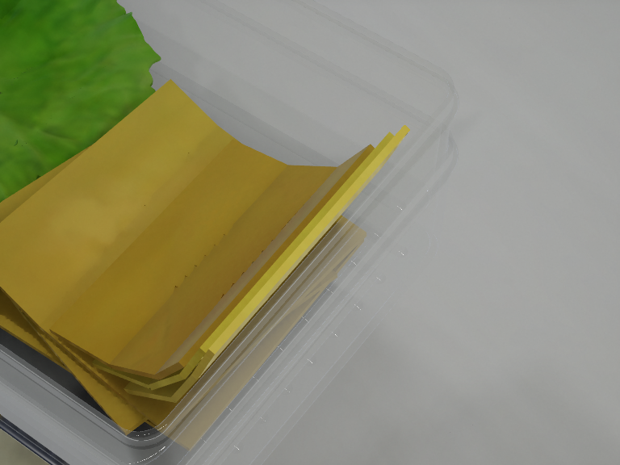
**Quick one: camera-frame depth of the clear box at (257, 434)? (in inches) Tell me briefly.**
Approximately 17.9in.

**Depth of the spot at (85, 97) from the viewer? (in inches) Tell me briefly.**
Approximately 19.8in.

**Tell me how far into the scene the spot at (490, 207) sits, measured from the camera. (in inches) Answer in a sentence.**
I'd estimate 20.4in.

